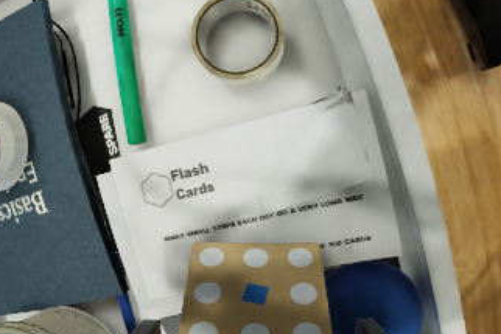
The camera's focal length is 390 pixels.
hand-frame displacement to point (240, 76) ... 0.9cm left / 11.9cm up / 2.7cm forward.
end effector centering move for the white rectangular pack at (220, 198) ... 1.8cm left / 5.9cm up.
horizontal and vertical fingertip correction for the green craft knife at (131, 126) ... 7.0cm left / 9.7cm up.
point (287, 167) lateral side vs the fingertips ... Right.
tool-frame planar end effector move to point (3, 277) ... 15.7cm left / 0.3cm up.
